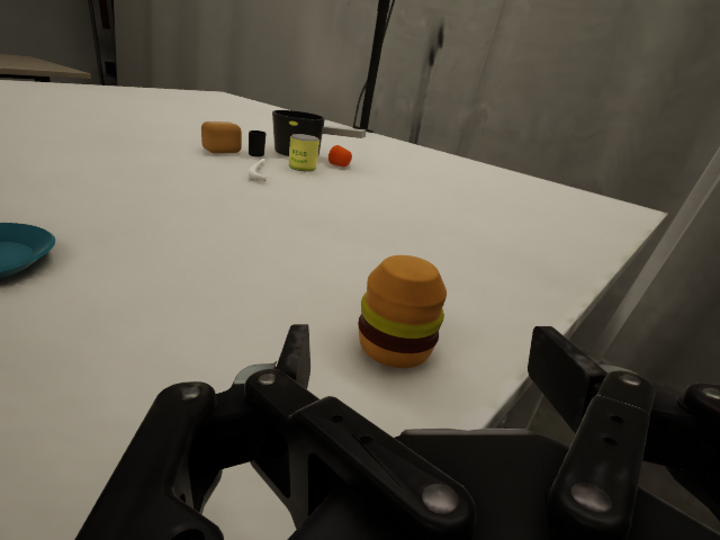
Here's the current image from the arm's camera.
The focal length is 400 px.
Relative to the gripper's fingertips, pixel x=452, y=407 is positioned 1.2 in right, 2.6 in down and 1.6 in forward.
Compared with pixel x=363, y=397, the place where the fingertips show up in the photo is higher.
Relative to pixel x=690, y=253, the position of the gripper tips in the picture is lower.
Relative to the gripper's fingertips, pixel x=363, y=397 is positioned 0.8 in left, 2.4 in down and 1.7 in forward.
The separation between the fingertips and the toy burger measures 2.4 in.
